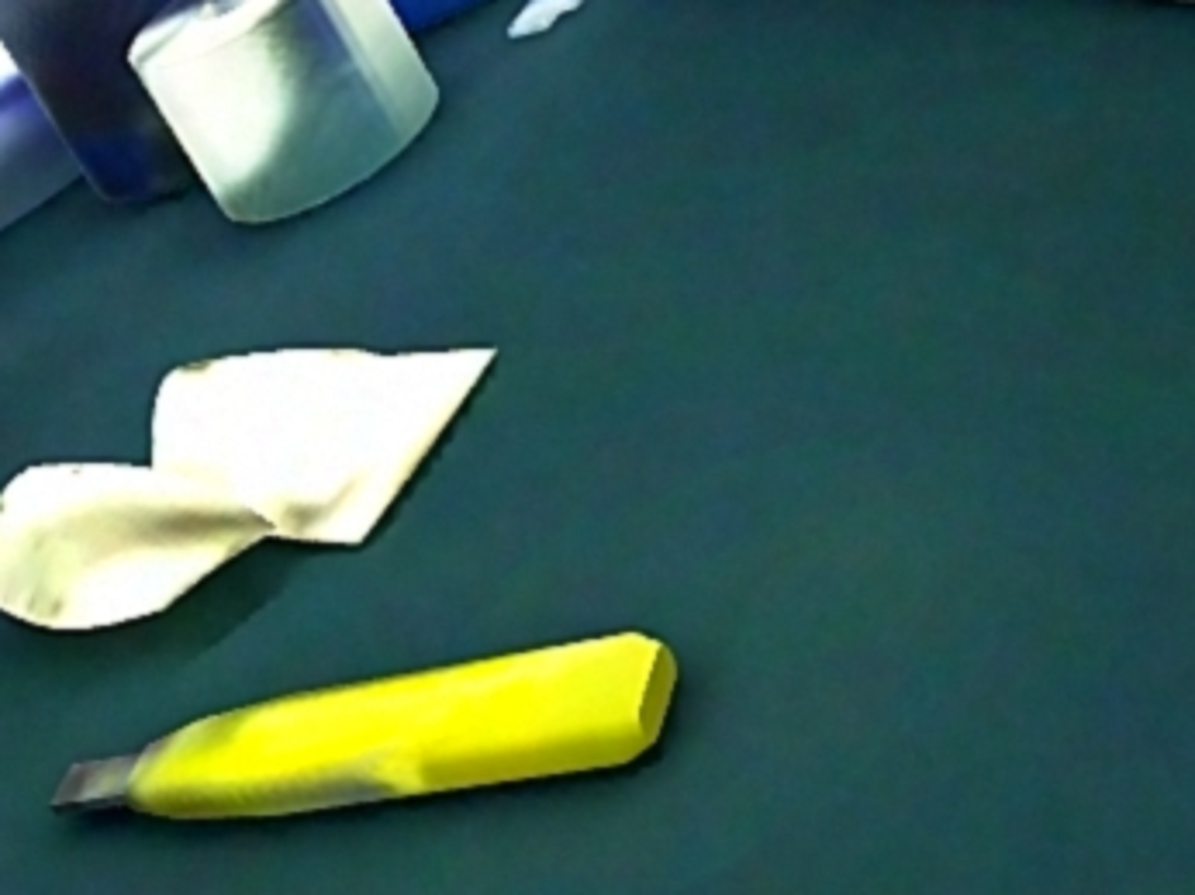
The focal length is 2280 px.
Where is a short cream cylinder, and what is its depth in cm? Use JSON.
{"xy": [253, 39], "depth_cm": 62.4}
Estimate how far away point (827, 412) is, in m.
0.431
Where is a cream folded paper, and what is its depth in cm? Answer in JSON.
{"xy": [132, 526], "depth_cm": 49.8}
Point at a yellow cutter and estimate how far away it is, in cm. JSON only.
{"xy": [595, 717], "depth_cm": 37.2}
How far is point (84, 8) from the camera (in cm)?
68.6
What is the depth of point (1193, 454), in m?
0.368
